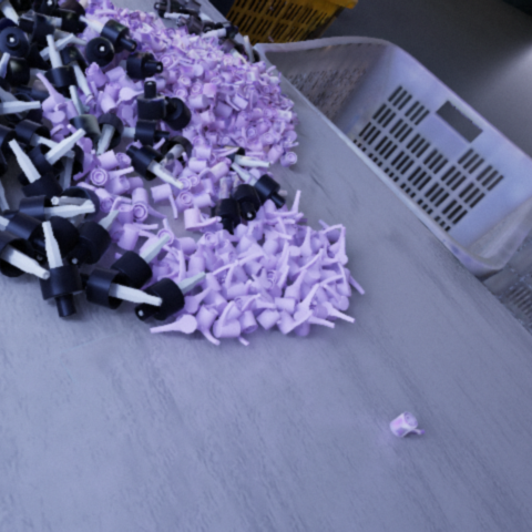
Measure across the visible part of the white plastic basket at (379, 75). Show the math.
Physical span ≈ 60.0 cm
Opposite edges: (329, 37), (524, 238)
Span in the image = sqrt((524 - 329)^2 + (238 - 37)^2) = 280 px
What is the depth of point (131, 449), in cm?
41.9
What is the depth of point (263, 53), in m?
1.121
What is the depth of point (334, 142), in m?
0.963
